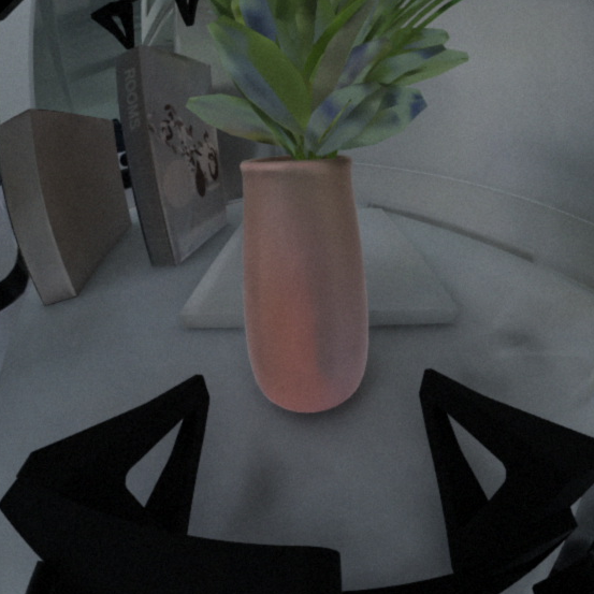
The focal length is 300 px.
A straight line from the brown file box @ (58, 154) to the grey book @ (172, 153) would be 155 mm long.
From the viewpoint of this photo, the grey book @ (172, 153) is 299 mm away.
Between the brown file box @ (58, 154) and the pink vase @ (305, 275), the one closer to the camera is the pink vase.
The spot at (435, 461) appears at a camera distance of 89 mm.
